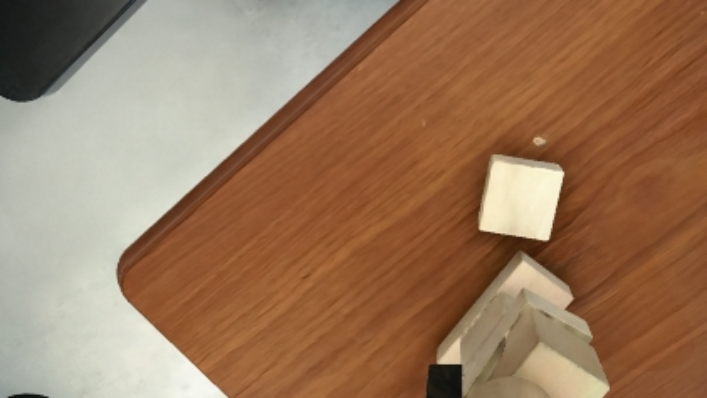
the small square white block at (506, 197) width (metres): 0.03
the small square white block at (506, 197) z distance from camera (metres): 0.30
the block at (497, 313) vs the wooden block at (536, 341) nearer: wooden block
